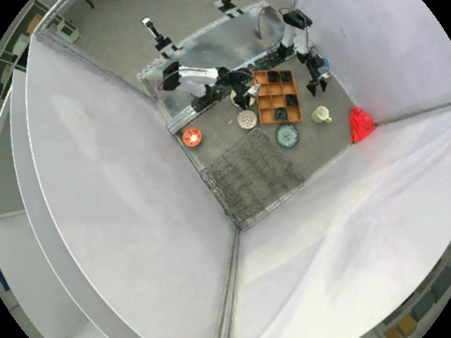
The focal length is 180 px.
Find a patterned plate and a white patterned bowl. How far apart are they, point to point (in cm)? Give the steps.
Patterned plate: pixel (287, 134), depth ≈ 103.3 cm
White patterned bowl: pixel (244, 121), depth ≈ 104.8 cm
Offset across the image ≈ 27.6 cm
Depth offset = 104.8 - 103.3 = 1.5 cm
Distance = sqrt(offset across the image^2 + depth offset^2) = sqrt(27.6^2 + 1.5^2) = 27.6 cm
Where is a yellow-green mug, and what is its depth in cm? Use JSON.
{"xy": [323, 114], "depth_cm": 95.8}
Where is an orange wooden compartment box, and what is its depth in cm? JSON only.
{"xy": [269, 99], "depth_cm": 103.0}
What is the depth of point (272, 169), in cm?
104.3
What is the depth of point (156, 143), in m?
0.797
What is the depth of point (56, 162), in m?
0.237
